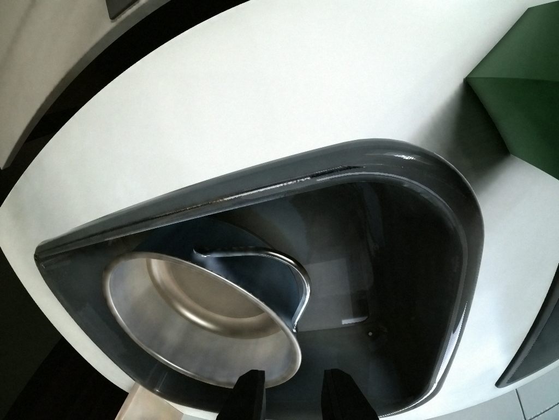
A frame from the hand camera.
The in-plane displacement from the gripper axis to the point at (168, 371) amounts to 0.11 m to the left and 0.08 m down.
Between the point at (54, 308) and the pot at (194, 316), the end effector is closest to the pot.
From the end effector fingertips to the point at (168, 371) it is 0.15 m.
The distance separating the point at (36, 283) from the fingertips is 0.23 m.
